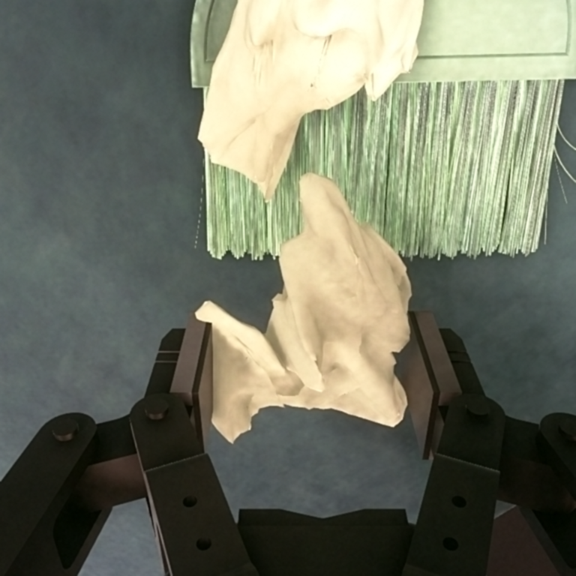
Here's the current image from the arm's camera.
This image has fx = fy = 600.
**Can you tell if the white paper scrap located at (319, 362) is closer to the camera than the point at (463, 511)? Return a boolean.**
false

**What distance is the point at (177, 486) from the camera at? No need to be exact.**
Estimated at 4 inches.

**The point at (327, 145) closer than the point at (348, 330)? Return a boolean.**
false

